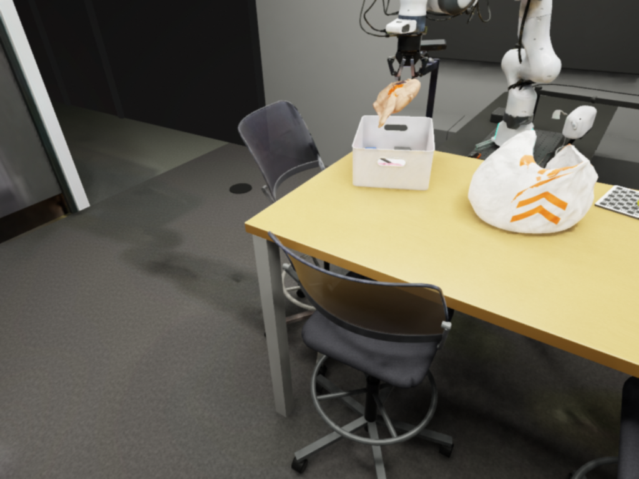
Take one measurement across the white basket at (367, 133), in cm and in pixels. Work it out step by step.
True span ≈ 27.9 cm
Opposite edges: (352, 149), (433, 154)
Apparent span = √((433 - 352)² + (154 - 149)²) = 81 px
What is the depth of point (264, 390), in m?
2.003
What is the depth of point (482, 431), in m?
1.801
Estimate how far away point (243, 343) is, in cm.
225.1
